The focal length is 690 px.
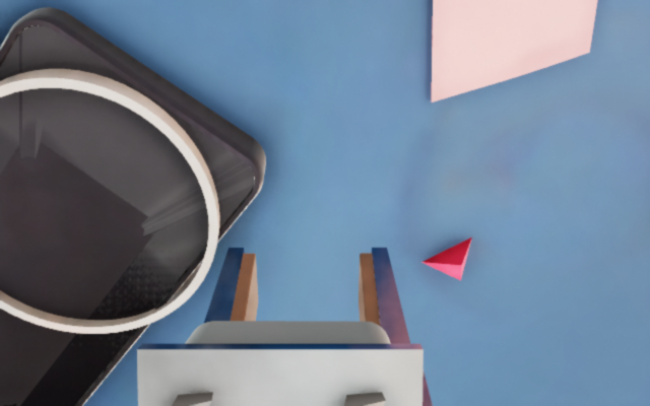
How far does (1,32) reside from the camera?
183 millimetres

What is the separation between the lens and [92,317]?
21.6cm

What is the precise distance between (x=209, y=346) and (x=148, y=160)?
0.133 m

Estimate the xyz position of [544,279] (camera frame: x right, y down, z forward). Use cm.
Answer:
(7.2, 2.5, 22.6)

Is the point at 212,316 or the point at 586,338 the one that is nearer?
the point at 212,316

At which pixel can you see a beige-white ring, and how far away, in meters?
(174, 131), 0.181 meters

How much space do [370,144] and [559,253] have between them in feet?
0.239

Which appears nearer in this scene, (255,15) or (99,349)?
(255,15)

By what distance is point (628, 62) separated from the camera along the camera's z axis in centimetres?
19.0

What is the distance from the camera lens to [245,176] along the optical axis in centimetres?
19.3

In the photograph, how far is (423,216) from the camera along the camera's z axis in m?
0.214

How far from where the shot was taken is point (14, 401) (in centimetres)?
23.2

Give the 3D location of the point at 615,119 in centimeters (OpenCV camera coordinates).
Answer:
(8.4, -2.4, 19.8)

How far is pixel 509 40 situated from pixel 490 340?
10.6cm

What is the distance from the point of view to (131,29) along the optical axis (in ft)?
0.599

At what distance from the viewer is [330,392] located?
6.5 cm

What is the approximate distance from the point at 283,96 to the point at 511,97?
64 millimetres

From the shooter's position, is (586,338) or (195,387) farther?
(586,338)
